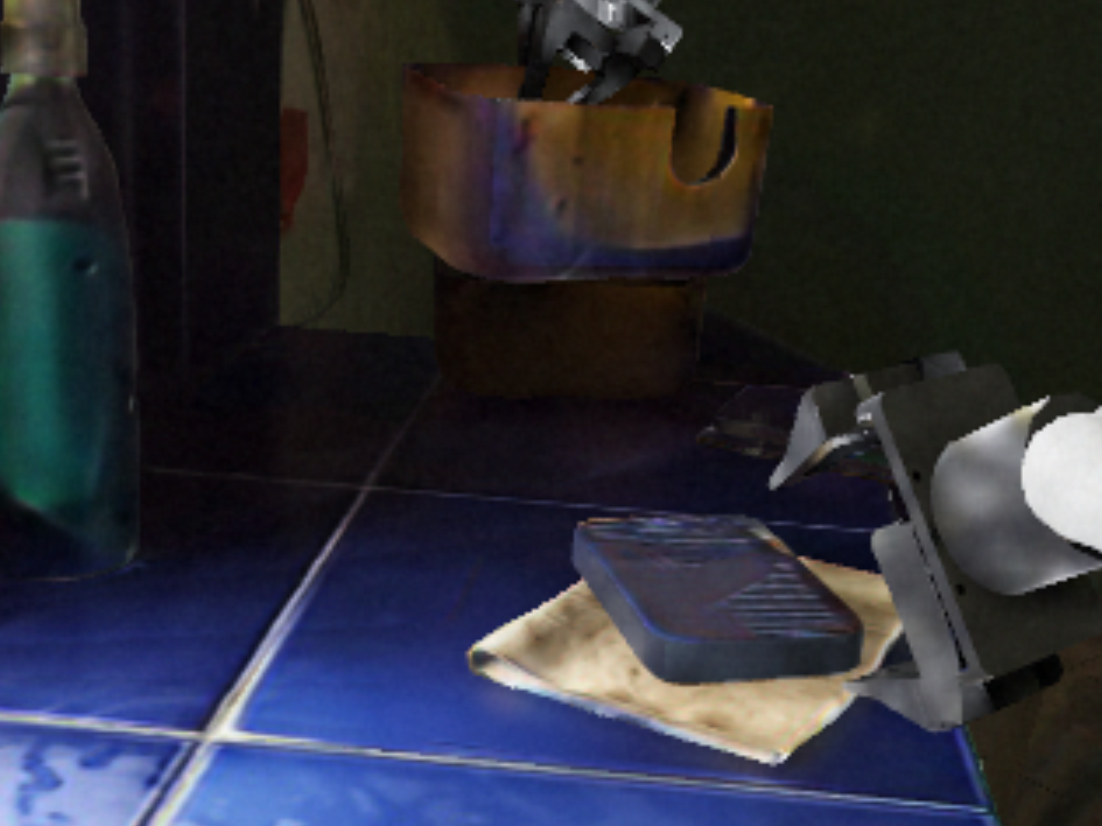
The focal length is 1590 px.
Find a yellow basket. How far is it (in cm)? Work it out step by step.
Location: (641, 215)
Endpoints: (398, 168), (762, 180)
Apparent span = √((762 - 398)² + (180 - 168)²) = 364 px
True span ≈ 19.9 cm
Depth = focal length · true span / apparent span = 1590 · 19.9 / 364 = 86.9 cm
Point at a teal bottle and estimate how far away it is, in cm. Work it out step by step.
Location: (64, 414)
Endpoints: (41, 77), (58, 580)
Apparent span = √((58 - 41)² + (580 - 77)²) = 503 px
True span ≈ 22.6 cm
Depth = focal length · true span / apparent span = 1590 · 22.6 / 503 = 71.4 cm
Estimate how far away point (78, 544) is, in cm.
73.0
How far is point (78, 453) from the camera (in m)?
0.718
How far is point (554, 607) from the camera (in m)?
0.728
